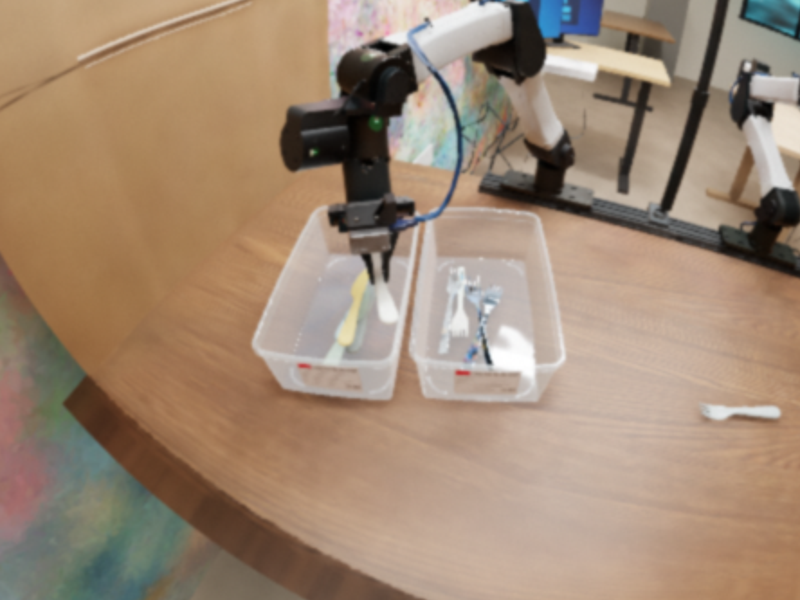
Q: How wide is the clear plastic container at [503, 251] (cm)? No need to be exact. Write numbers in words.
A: eighteen centimetres
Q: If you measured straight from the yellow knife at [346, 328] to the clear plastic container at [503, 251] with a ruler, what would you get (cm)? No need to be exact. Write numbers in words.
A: thirty-one centimetres
